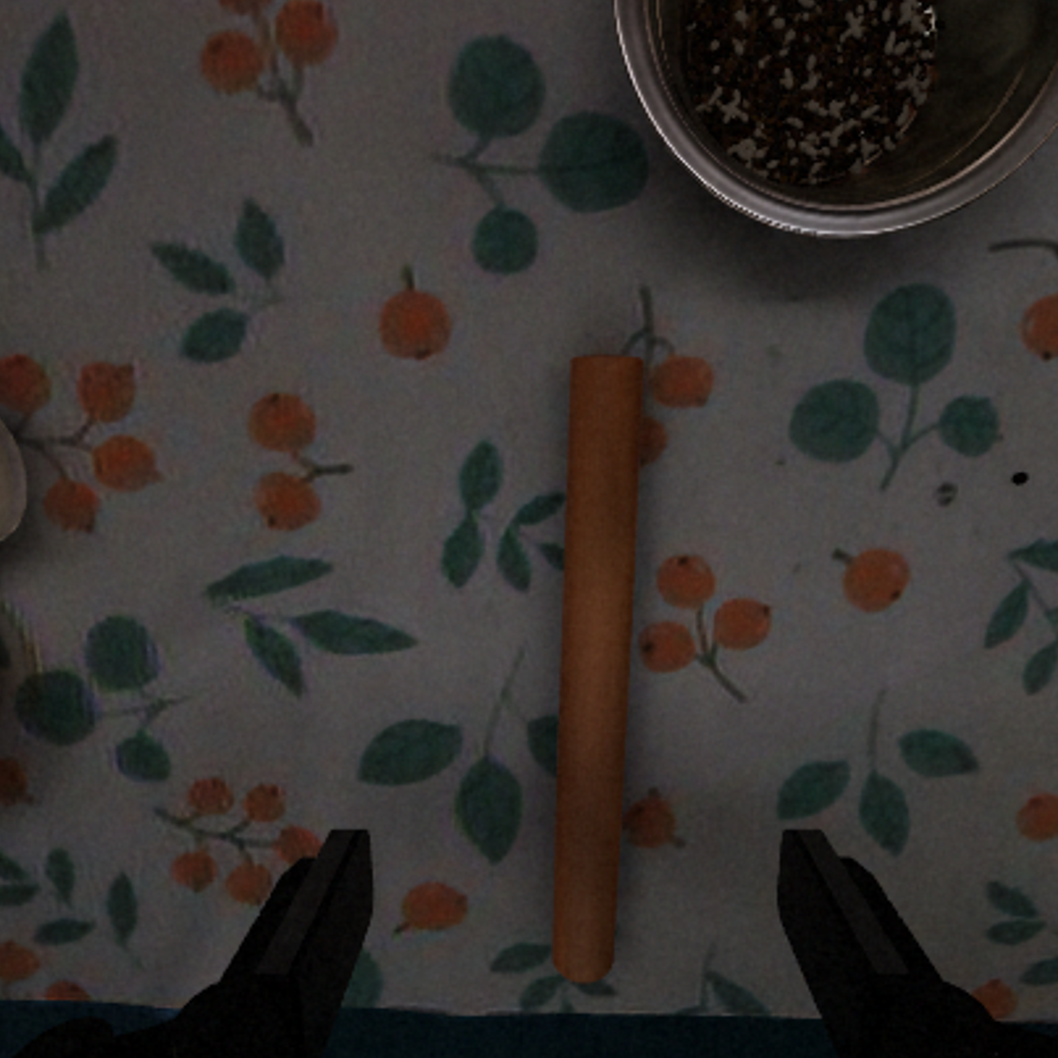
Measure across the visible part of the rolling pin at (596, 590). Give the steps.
True span ≈ 23.8 cm
Edge pixels: (580, 981), (607, 354)
Span in the image = √((607 − 580)² + (981 − 354)²) = 628 px
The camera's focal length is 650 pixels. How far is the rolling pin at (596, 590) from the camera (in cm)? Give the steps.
Distance from the camera = focal length × true span / span in the image = 650 × 23.8 / 628 = 24.6 cm
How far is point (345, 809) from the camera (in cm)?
27.5
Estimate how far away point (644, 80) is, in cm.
17.9
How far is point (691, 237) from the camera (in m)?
0.23
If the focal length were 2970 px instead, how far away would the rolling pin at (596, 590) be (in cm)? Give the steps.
Distance from the camera = focal length × true span / span in the image = 2970 × 23.8 / 628 = 112.6 cm
